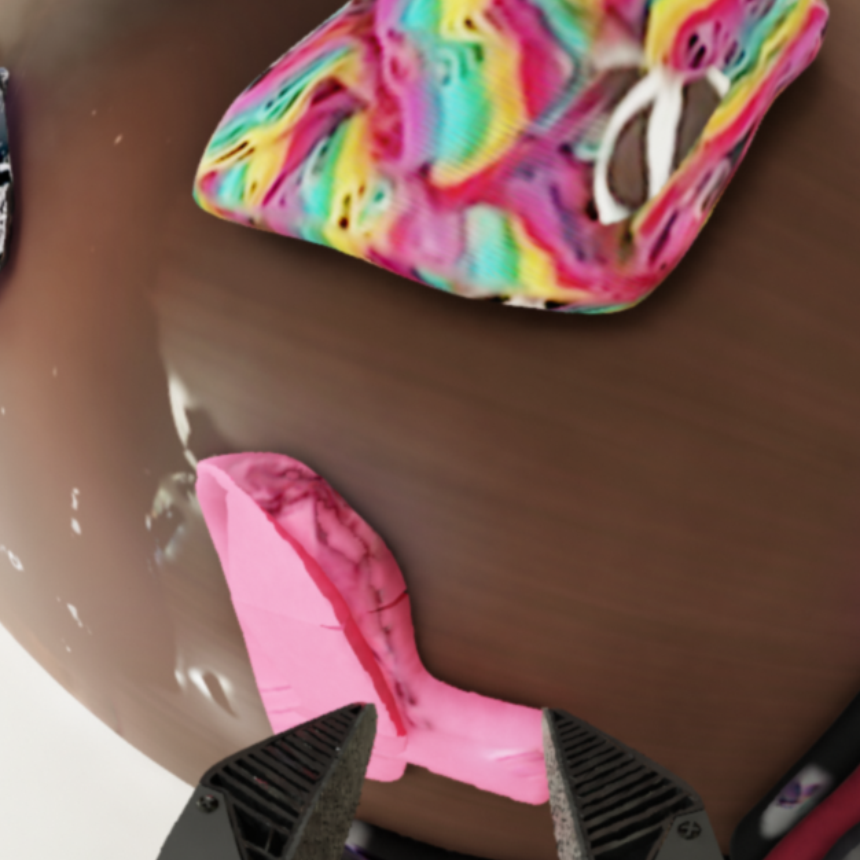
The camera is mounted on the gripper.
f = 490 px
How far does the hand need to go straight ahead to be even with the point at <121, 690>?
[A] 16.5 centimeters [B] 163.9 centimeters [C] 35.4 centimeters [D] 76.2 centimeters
A
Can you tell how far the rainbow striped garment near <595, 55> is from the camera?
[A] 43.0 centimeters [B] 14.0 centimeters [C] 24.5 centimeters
B
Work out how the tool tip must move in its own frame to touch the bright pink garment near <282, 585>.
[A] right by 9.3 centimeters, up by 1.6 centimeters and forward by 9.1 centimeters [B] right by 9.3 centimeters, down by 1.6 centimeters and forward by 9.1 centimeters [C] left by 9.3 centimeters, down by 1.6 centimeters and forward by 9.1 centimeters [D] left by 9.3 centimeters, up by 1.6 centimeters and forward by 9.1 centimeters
C
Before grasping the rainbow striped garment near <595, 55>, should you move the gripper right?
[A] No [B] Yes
B
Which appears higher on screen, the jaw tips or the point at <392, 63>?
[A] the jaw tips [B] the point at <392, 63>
B
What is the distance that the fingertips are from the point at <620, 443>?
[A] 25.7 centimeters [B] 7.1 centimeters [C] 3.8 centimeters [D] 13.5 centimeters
D
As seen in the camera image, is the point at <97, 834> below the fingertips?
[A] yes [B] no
A
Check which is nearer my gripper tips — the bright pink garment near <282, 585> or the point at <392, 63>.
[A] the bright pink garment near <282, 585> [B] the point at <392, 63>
A
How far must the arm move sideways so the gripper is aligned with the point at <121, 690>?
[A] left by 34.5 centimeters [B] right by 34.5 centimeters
A
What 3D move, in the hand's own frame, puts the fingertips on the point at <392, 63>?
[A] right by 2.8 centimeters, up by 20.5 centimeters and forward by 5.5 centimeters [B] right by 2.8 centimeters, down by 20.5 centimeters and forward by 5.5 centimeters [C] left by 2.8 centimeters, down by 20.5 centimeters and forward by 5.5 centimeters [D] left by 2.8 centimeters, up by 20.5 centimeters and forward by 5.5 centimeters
D
